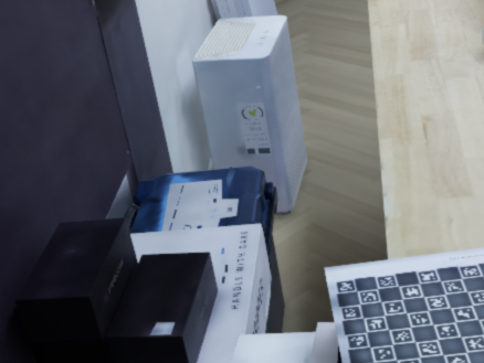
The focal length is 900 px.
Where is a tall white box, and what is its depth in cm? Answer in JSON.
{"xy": [232, 72], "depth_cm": 243.0}
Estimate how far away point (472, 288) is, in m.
0.853
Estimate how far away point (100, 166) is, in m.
1.718
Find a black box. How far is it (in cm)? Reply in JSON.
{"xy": [178, 315], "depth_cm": 123.8}
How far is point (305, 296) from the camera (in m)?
2.242
